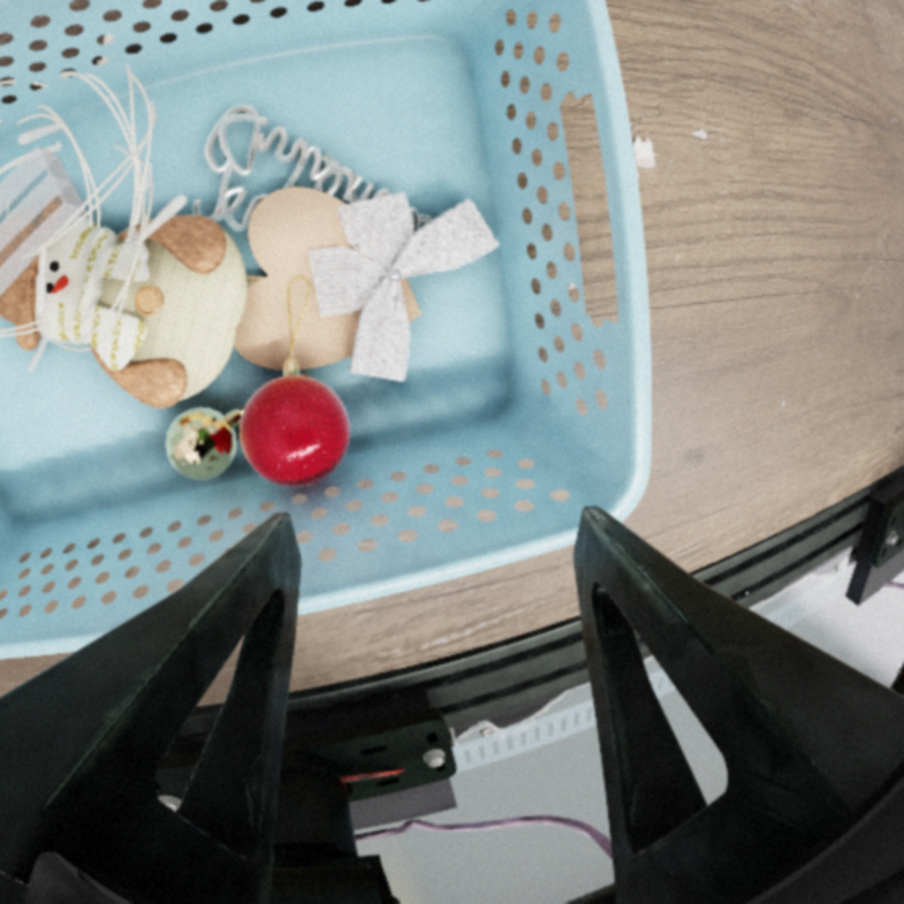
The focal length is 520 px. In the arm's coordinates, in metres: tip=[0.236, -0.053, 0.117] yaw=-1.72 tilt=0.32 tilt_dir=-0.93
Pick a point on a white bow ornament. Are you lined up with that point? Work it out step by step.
White bow ornament: pixel (460, 245)
Going straight down, the gripper lands at: (365, 377)
Error right in the image ~ 0.036 m
Error up in the image ~ 0.055 m
Image right, in the arm's axes = (cos(yaw), sin(yaw)) = (cos(-1.72), sin(-1.72)) = (-0.149, -0.989)
Image up, in the arm's axes = (-sin(yaw), cos(yaw)) = (0.989, -0.149)
Move = error right * image right + error up * image up = 0.036 * (-0.149, -0.989) + 0.055 * (0.989, -0.149) = (0.049, -0.044) m
Goal = tip + move = (0.236, -0.053) + (0.049, -0.044) = (0.285, -0.097) m
Length of the move = sqrt(0.049**2 + (-0.044)**2) = 0.066 m
Lined up (within 0.02 m)? 0.066 >= 0.02, so no
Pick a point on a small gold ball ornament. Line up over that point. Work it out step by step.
Small gold ball ornament: pixel (196, 435)
Going straight down, the gripper lands at: (365, 377)
Error right in the image ~ -0.070 m
Error up in the image ~ -0.011 m
Image right, in the arm's axes = (cos(yaw), sin(yaw)) = (cos(-1.72), sin(-1.72)) = (-0.149, -0.989)
Image up, in the arm's axes = (-sin(yaw), cos(yaw)) = (0.989, -0.149)
Move = error right * image right + error up * image up = -0.070 * (-0.149, -0.989) + (-0.011) * (0.989, -0.149) = (0.000, 0.071) m
Goal = tip + move = (0.236, -0.053) + (0.000, 0.071) = (0.236, 0.018) m
Length of the move = sqrt(0.000**2 + 0.071**2) = 0.071 m
Lined up before the move (within 0.02 m)? 0.071 >= 0.02, so no
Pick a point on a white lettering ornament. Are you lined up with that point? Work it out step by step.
White lettering ornament: pixel (222, 202)
Going straight down, the gripper lands at: (365, 377)
Error right in the image ~ -0.055 m
Error up in the image ~ 0.078 m
Image right, in the arm's axes = (cos(yaw), sin(yaw)) = (cos(-1.72), sin(-1.72)) = (-0.149, -0.989)
Image up, in the arm's axes = (-sin(yaw), cos(yaw)) = (0.989, -0.149)
Move = error right * image right + error up * image up = -0.055 * (-0.149, -0.989) + 0.078 * (0.989, -0.149) = (0.085, 0.043) m
Goal = tip + move = (0.236, -0.053) + (0.085, 0.043) = (0.321, -0.010) m
Length of the move = sqrt(0.085**2 + 0.043**2) = 0.095 m
Lined up (within 0.02 m)? 0.095 >= 0.02, so no
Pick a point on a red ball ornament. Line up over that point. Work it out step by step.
Red ball ornament: pixel (312, 426)
Going straight down, the gripper lands at: (365, 377)
Error right in the image ~ -0.023 m
Error up in the image ~ -0.007 m
Image right, in the arm's axes = (cos(yaw), sin(yaw)) = (cos(-1.72), sin(-1.72)) = (-0.149, -0.989)
Image up, in the arm's axes = (-sin(yaw), cos(yaw)) = (0.989, -0.149)
Move = error right * image right + error up * image up = -0.023 * (-0.149, -0.989) + (-0.007) * (0.989, -0.149) = (-0.003, 0.024) m
Goal = tip + move = (0.236, -0.053) + (-0.003, 0.024) = (0.233, -0.029) m
Length of the move = sqrt((-0.003)**2 + 0.024**2) = 0.024 m
Lined up before the move (within 0.02 m)? 0.024 >= 0.02, so no
